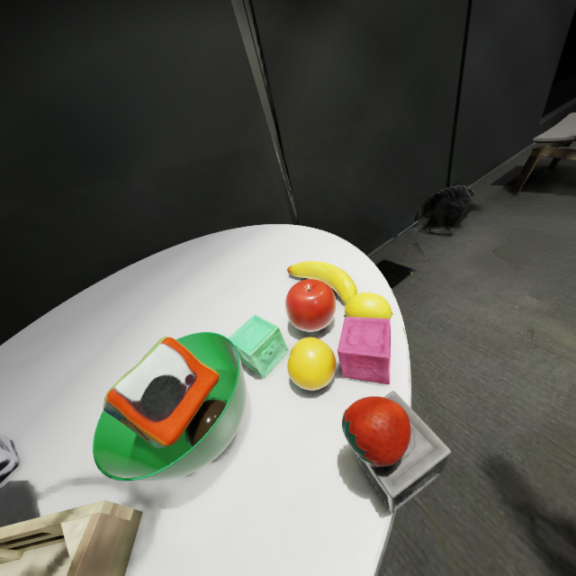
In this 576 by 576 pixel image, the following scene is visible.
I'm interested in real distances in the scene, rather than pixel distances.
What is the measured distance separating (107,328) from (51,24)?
864mm

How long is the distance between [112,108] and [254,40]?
600mm

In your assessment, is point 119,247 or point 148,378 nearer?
point 148,378

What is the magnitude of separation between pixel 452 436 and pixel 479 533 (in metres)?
0.236

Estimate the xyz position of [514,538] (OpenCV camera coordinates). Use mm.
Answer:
(589, 652, 603)

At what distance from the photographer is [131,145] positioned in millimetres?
829

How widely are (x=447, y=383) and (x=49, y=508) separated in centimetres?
113.7

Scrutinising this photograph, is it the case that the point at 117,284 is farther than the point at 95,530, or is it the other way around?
the point at 117,284

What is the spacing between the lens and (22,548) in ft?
0.749

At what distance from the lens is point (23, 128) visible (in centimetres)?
69.3

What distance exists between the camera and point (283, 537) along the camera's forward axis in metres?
0.193

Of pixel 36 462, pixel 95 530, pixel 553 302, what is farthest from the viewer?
pixel 553 302

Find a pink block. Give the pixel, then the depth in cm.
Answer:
(357, 335), 26.9 cm

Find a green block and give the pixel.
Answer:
[264, 346]

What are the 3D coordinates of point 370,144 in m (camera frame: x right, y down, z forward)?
(0.479, -0.834, 1.348)

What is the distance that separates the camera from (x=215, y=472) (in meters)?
0.245

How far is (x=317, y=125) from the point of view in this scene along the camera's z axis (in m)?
1.126

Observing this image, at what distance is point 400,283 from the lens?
143.9cm

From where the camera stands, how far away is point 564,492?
0.639 m

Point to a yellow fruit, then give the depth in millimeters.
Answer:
(306,361), 261 millimeters

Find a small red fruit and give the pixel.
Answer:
(368,435)
